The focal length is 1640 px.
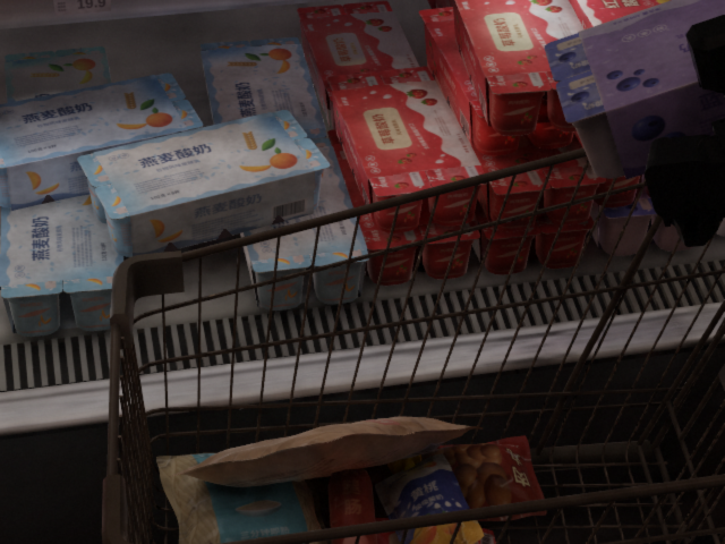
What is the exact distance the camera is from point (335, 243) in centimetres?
175.7

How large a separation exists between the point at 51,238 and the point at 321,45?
0.52m

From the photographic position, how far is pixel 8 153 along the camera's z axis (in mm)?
1775

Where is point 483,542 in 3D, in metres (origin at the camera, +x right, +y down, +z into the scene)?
(0.111, 0.250, 1.514)

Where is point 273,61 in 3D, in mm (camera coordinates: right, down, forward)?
(-112, -265, 2065)

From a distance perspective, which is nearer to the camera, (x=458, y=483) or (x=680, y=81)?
(x=680, y=81)

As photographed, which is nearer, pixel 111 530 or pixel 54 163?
pixel 111 530

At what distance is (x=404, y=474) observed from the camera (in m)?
1.54

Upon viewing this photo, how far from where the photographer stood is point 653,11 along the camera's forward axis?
1.24 metres

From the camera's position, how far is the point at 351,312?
1.78 meters

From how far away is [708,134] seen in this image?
116.6cm

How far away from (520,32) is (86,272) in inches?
20.84

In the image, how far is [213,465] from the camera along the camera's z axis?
143.9cm

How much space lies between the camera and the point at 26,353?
1712 mm

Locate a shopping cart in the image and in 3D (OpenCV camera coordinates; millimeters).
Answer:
(131, 283), at (-201, 10, 1430)

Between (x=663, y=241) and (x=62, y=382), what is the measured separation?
2.250 ft

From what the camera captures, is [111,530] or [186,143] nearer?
[111,530]

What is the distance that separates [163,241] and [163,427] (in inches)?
7.83
